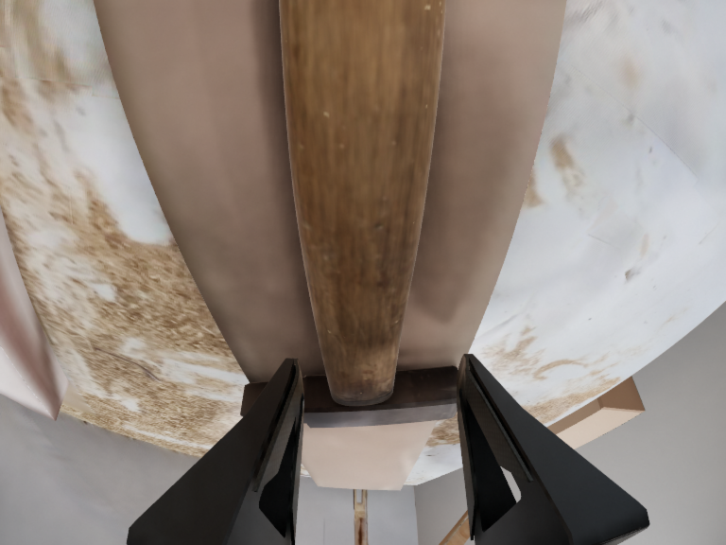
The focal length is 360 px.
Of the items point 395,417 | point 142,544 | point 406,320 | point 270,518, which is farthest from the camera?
point 395,417

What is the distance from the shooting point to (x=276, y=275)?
0.380 feet

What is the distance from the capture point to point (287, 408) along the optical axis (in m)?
0.091

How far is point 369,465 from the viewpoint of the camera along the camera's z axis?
284 millimetres

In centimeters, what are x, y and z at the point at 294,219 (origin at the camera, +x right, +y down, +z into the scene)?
(-1.9, -1.5, 10.0)

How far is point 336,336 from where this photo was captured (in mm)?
109

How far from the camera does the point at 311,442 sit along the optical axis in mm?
234

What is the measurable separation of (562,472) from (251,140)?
106mm

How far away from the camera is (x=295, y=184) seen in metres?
0.074

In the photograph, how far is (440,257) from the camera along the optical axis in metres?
0.112

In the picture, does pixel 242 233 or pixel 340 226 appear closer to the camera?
pixel 340 226

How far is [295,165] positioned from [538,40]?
0.202ft

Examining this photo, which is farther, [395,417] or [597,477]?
[395,417]

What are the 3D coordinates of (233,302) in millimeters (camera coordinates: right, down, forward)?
(-46, 11, 125)

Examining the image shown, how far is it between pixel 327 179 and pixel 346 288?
0.032 m

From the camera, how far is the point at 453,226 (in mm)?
103
